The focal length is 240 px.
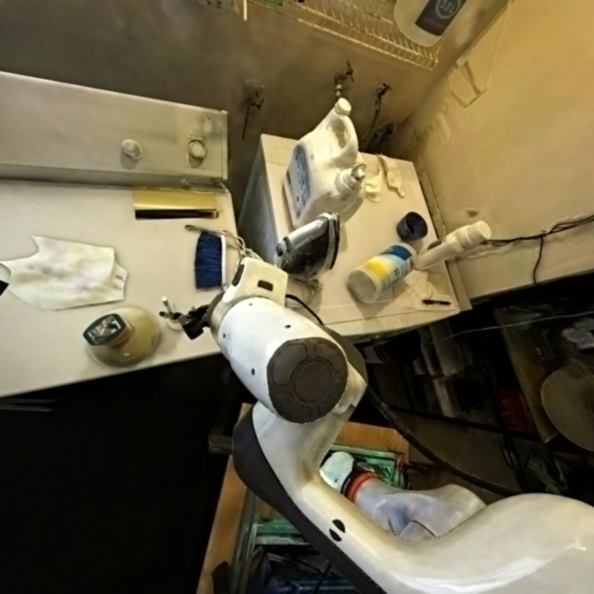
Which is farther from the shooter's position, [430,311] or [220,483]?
[220,483]

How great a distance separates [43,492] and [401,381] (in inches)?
86.40

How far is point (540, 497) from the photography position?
17.6 centimetres

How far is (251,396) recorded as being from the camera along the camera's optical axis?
5.015ft

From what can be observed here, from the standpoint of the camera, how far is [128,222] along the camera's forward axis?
0.643m

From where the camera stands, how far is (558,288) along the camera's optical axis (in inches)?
36.16

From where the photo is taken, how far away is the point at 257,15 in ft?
2.299

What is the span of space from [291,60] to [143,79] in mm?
499

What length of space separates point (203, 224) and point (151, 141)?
0.228 meters

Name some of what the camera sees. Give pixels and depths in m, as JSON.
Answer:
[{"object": "crumpled cloth", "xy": [39, 277], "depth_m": 0.538}, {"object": "large white jug", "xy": [325, 177], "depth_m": 0.583}, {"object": "shiny gold slab", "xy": [192, 197], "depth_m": 0.719}, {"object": "blue cup", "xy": [421, 233], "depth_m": 0.904}]

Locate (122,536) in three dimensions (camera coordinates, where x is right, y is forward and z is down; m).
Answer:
(-0.838, 1.159, 1.150)

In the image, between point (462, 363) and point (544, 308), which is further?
point (462, 363)

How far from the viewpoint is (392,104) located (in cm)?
108.2

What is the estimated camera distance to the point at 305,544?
0.638 m

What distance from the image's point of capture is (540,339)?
1.173m

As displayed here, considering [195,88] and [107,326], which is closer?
[107,326]

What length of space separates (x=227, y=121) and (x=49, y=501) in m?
1.758

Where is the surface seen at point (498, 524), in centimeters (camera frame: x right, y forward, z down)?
(14.0, 16.8, 15.9)
